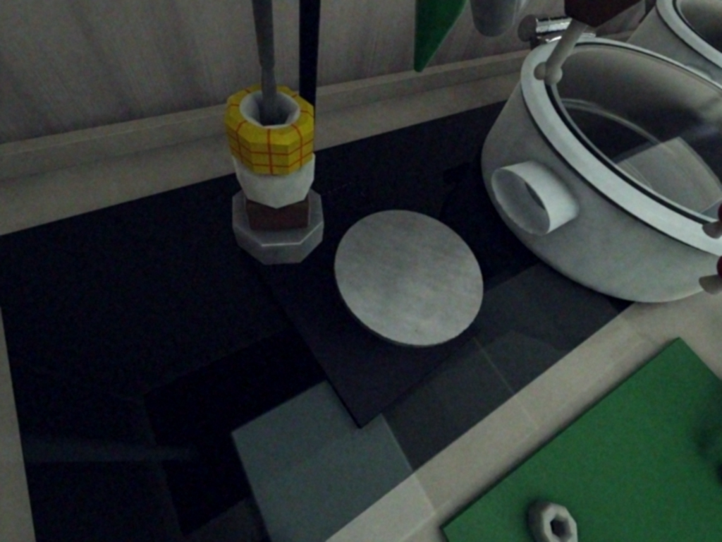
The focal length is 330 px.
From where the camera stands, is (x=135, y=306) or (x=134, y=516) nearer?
(x=134, y=516)

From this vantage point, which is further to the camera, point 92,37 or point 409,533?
point 92,37

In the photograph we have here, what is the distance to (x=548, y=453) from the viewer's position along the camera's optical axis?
0.273 meters

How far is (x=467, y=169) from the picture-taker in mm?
437

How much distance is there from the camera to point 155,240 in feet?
1.026

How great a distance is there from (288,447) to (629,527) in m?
0.272

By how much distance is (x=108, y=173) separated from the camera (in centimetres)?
34.5

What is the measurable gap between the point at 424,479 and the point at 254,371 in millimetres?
158

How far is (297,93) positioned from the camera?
417mm

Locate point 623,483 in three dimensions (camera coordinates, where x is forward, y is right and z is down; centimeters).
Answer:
(27.1, 21.6, 17.5)

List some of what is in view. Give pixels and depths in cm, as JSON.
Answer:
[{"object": "black stand", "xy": [407, 314], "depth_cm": 21.2}, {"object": "white octagonal ring", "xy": [552, 512], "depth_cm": 23.7}]

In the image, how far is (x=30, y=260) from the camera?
0.284 meters

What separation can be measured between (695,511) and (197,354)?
0.428m

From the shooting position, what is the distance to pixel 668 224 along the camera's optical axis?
0.265m

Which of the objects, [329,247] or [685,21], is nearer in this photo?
[329,247]

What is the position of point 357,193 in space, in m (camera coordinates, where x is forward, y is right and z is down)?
(0.372, -0.004, -0.087)

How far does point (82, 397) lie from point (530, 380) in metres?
0.369

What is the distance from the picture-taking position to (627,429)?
0.965 ft
